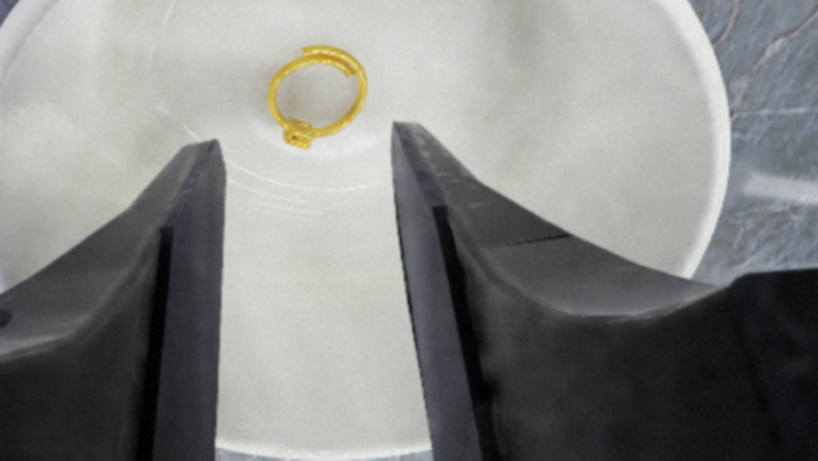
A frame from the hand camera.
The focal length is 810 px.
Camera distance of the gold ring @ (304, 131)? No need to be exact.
The gold ring @ (304, 131) sits about 18 centimeters away.

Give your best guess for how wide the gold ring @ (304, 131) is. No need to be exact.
Just about 2 centimeters.

